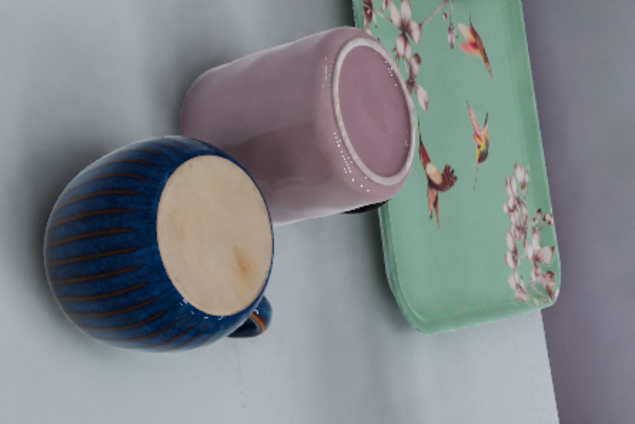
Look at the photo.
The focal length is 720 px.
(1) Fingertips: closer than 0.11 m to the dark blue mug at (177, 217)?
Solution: no
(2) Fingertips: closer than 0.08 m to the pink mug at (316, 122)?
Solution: no
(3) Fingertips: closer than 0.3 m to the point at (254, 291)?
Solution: yes
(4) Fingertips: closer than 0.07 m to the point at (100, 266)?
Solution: no
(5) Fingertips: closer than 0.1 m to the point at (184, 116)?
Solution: no
